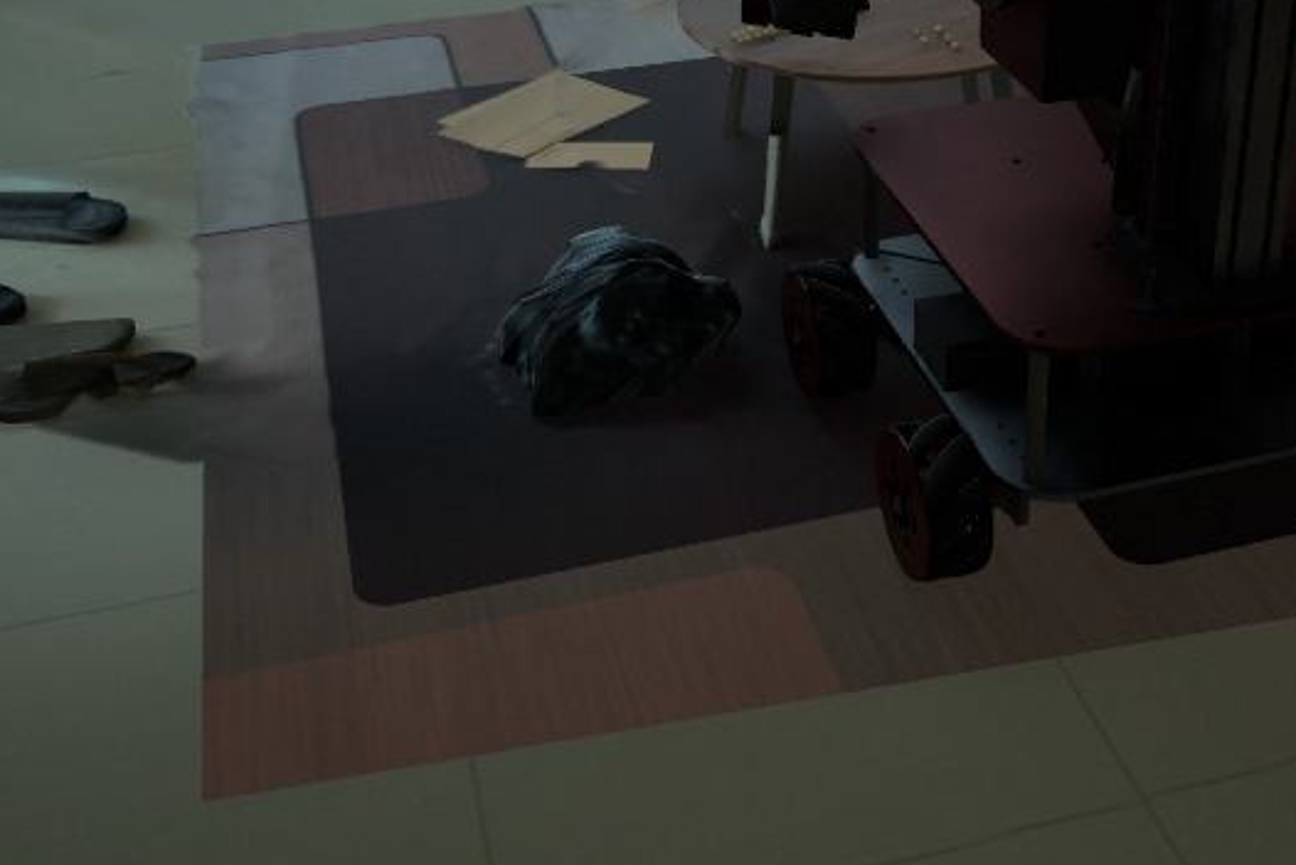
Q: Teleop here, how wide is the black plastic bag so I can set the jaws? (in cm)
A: 27 cm
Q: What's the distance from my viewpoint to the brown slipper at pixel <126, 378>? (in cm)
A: 227 cm
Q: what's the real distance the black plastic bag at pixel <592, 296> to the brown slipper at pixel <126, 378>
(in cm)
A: 63 cm
